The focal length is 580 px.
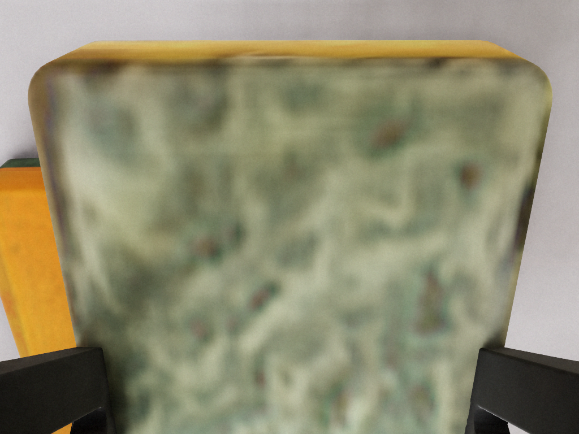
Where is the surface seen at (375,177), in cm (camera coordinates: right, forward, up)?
(1.2, 8.2, 0.6)

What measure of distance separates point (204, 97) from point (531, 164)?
4.6cm

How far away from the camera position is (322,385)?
9.8 centimetres

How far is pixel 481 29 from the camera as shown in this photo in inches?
5.49

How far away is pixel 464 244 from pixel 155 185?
46 mm

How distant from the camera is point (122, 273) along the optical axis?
0.089m

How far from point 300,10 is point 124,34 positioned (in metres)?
0.043

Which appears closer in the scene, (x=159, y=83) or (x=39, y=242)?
(x=159, y=83)

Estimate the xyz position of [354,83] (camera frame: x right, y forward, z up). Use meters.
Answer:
(0.009, 0.076, 0.018)

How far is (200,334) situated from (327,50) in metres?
0.049

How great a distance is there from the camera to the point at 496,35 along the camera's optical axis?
0.140 meters

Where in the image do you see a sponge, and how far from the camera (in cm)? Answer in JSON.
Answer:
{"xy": [195, 247], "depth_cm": 8.7}

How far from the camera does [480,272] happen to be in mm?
88

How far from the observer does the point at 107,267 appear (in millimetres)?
88

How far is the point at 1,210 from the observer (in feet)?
0.452

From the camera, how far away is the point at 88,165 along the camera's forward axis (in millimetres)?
81

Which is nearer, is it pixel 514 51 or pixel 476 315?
pixel 476 315

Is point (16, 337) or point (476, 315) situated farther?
point (16, 337)
